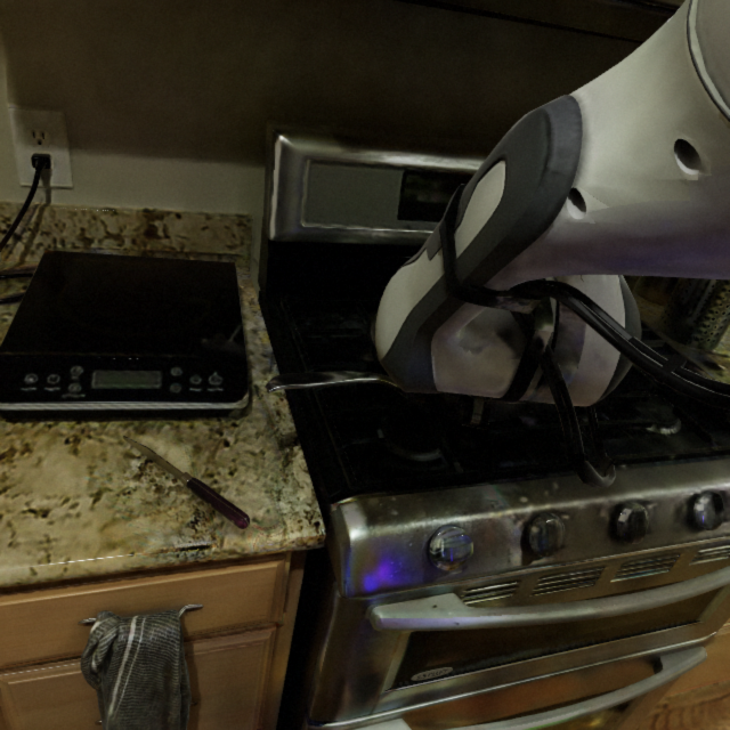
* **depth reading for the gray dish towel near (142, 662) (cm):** 63.9
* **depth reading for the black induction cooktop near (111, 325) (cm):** 79.4
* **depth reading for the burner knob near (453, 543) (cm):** 65.5
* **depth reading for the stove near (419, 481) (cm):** 69.9
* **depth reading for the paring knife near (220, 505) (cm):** 63.2
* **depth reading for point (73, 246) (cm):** 102.5
